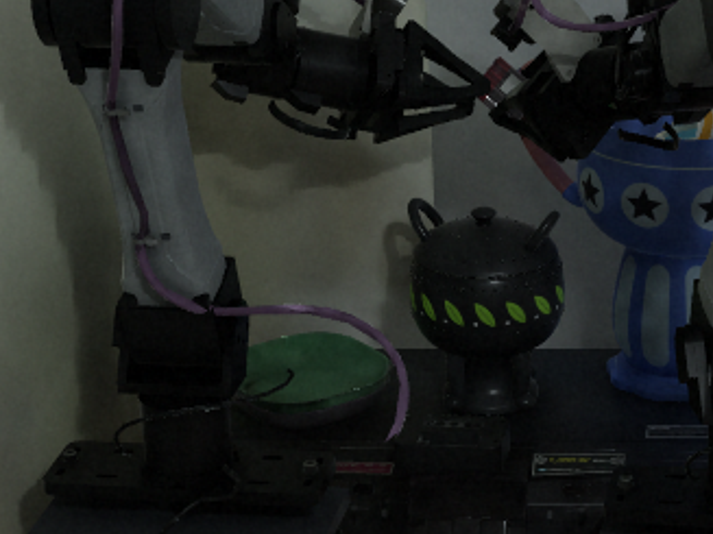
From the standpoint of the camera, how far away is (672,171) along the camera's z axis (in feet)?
6.361

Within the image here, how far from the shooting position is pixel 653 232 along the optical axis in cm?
196.4

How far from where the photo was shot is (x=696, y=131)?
2.009 meters

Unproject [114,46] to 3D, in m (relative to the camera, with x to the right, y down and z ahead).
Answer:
(-0.148, -0.135, 1.513)

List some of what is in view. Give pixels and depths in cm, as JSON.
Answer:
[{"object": "black pot lid", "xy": [520, 253], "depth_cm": 197.2}]

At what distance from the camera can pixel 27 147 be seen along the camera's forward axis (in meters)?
1.771

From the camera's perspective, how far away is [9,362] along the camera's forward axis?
180.2cm

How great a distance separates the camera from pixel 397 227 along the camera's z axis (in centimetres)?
215.8

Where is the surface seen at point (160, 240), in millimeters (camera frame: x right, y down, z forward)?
(-130, -17, 1634)

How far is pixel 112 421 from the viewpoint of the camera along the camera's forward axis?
190.0 centimetres

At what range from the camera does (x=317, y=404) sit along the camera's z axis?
1.990 meters

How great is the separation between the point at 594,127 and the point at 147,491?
44.3 centimetres
